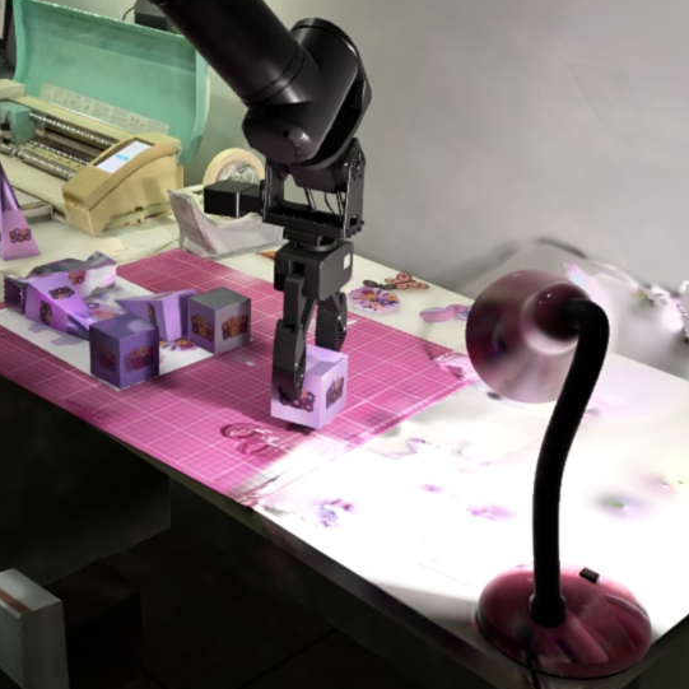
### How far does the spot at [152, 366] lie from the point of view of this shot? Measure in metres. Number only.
1.38

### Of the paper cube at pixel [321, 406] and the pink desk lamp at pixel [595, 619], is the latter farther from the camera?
no

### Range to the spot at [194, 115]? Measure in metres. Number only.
1.93

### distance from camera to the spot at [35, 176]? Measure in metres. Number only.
2.00

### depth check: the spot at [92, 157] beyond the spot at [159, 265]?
yes

